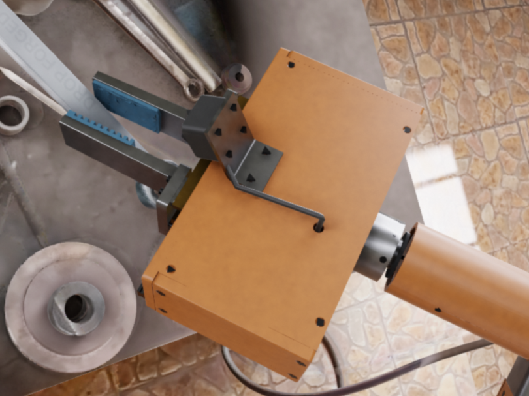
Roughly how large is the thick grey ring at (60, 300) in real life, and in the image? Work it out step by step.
Actual size ≈ 4.5 cm
Edge pixels: (47, 308), (105, 308)
Size in the image = 105 - 47 = 58 px
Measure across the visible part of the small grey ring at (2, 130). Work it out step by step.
Actual size ≈ 3.4 cm
Edge pixels: (0, 133), (18, 97)
Size in the image = √((18 - 0)² + (133 - 97)²) = 40 px
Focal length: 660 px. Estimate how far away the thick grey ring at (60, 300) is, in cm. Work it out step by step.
Depth = focal length × actual size / size in the image = 660 × 4.5 / 58 = 51.2 cm
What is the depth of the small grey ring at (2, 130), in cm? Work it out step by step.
Depth = focal length × actual size / size in the image = 660 × 3.4 / 40 = 56.1 cm
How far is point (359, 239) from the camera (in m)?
0.322
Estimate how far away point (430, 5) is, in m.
1.882
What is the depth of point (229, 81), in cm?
67.0
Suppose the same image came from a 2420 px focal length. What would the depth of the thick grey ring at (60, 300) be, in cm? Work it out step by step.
Depth = focal length × actual size / size in the image = 2420 × 4.5 / 58 = 187.8 cm
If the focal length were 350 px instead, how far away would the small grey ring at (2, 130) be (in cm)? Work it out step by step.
Depth = focal length × actual size / size in the image = 350 × 3.4 / 40 = 29.8 cm
